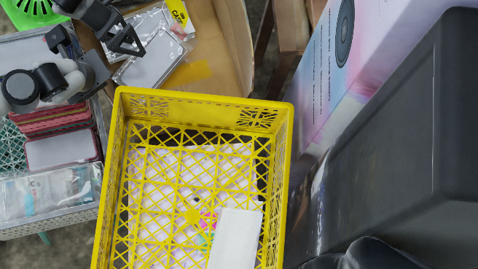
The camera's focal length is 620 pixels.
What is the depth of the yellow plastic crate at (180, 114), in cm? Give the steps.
Real size ≈ 31.9 cm
Edges: (99, 199), (286, 218)
Size in pixels = √((286 − 99)² + (218 − 199)²) = 188 px
Depth = focal length × real size / size in pixels = 620 × 31.9 / 188 = 105.2 cm
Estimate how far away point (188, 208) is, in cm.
116.2
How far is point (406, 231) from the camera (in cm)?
94.7
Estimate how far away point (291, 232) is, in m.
1.758
